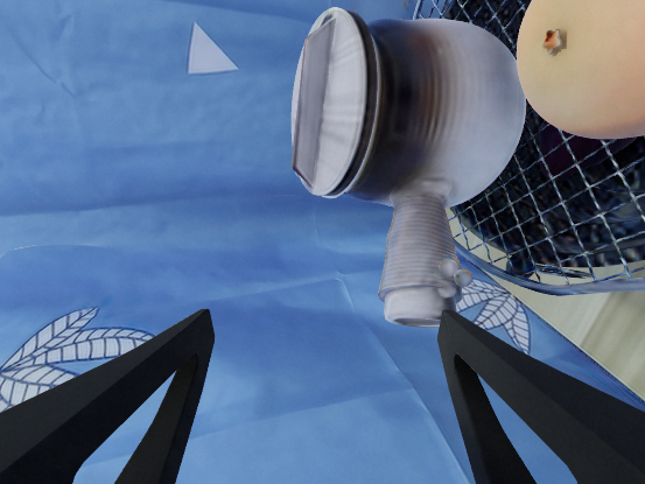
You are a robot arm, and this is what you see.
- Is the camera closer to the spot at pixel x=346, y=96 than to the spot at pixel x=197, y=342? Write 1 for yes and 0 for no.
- 0
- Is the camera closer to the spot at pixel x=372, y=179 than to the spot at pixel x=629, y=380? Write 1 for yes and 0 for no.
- 1
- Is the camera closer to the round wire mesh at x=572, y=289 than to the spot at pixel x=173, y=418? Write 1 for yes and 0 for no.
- 0
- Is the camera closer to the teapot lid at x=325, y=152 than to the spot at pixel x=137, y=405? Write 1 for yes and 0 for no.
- 0
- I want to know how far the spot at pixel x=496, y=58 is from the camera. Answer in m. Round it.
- about 0.17 m
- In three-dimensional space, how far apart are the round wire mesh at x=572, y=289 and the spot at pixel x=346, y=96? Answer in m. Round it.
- about 0.15 m
